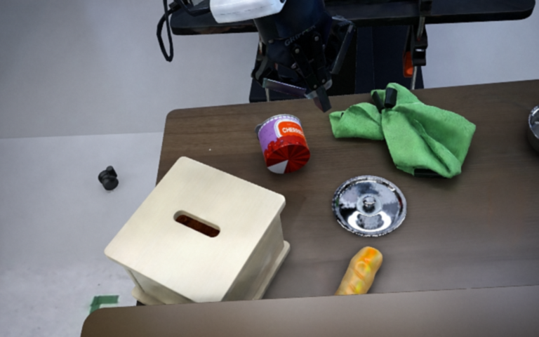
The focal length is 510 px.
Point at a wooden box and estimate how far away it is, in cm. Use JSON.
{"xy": [244, 227], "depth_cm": 55.2}
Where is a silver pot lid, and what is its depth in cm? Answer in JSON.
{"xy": [380, 209], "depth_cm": 67.5}
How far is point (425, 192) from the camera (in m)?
0.688
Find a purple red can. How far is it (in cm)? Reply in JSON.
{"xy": [284, 151], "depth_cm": 69.1}
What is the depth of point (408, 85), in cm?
159.4
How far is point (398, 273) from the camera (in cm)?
62.0
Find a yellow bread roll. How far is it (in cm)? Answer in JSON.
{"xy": [356, 273], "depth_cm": 60.2}
